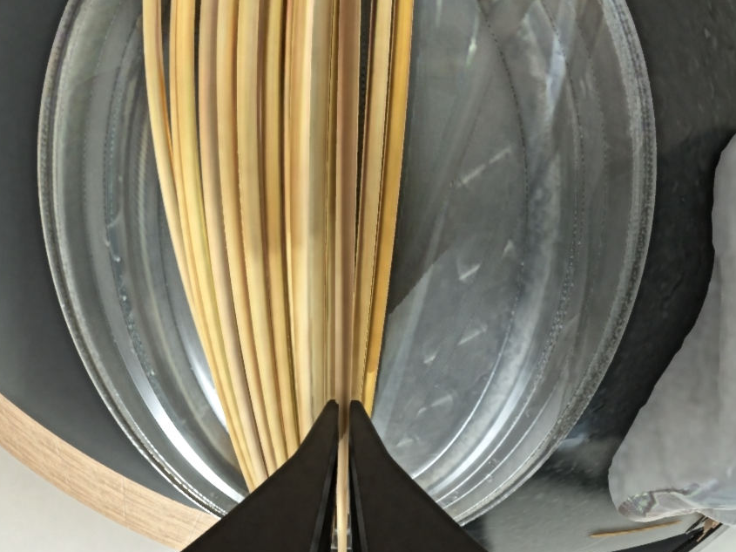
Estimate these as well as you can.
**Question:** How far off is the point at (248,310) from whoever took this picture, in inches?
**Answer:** 3.4 inches.

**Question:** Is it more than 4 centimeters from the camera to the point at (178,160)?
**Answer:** Yes.

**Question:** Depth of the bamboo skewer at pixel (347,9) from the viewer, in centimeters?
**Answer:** 5.7 centimeters.

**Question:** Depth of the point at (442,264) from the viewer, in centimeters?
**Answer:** 11.1 centimeters.

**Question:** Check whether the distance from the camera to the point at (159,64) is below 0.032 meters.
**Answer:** No.

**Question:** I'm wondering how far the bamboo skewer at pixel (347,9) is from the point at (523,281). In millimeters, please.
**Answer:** 97 millimeters.

